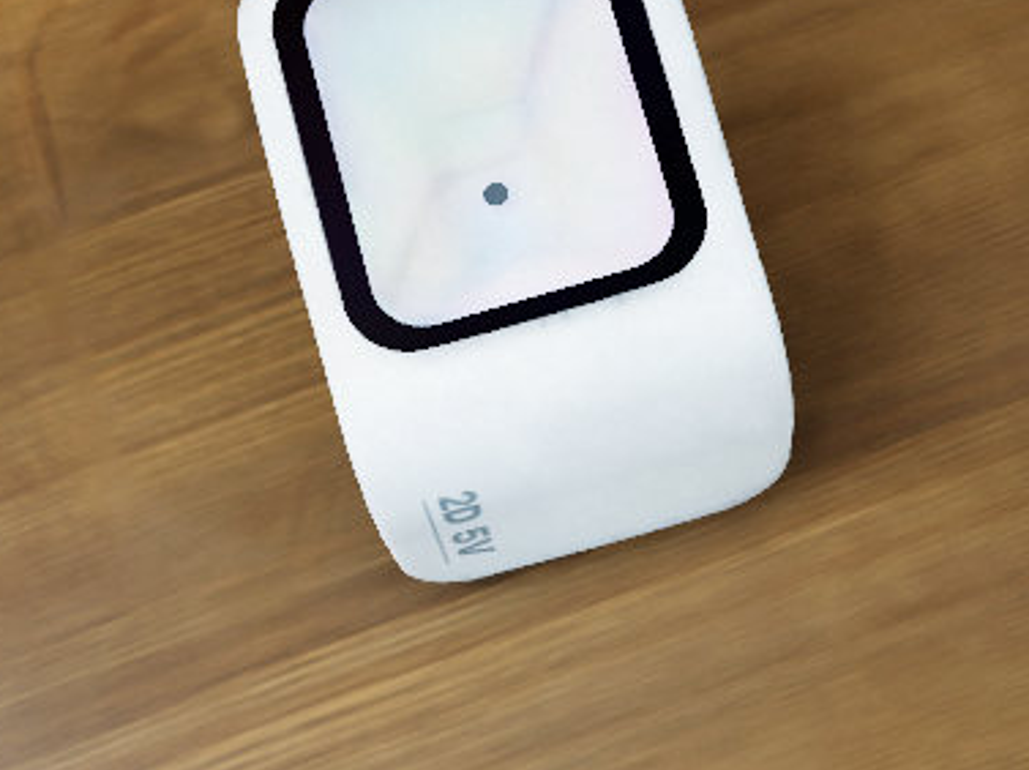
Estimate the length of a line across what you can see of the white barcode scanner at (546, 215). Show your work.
Actual size: about 8.7 cm
Endpoints: (300, 284), (730, 164)
Apparent size = sqrt((730 - 300)^2 + (284 - 164)^2) = 446 px
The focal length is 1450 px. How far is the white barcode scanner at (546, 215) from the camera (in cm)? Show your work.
Depth = focal length * actual size / apparent size = 1450 * 8.7 / 446 = 28.3 cm
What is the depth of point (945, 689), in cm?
30.3
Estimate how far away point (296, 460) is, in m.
0.347
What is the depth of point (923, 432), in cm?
32.8
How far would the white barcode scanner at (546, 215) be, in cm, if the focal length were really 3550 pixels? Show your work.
Depth = focal length * actual size / apparent size = 3550 * 8.7 / 446 = 69.2 cm
